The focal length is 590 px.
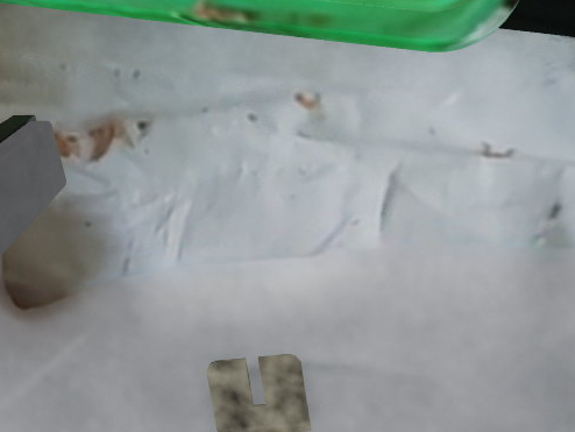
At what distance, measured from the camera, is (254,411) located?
0.891 feet

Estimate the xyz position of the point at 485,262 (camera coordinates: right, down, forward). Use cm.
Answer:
(8.4, 2.0, 24.5)

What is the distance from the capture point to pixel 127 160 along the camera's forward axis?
265 millimetres

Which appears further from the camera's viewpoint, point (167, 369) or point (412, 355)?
point (167, 369)

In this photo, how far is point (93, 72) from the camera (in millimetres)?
260

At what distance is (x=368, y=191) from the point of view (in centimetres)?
24.7

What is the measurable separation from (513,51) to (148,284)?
185 millimetres

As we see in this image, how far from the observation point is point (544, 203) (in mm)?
238

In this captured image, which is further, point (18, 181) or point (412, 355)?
point (412, 355)

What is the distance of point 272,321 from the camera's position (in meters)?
0.265

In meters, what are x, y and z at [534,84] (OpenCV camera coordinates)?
(0.099, -0.052, 0.231)

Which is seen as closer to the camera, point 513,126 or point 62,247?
point 513,126

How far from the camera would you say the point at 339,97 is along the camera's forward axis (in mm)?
244

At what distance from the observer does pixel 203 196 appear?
0.857ft

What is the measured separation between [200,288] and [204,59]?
0.100 meters

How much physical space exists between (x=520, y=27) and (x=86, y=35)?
0.181 meters

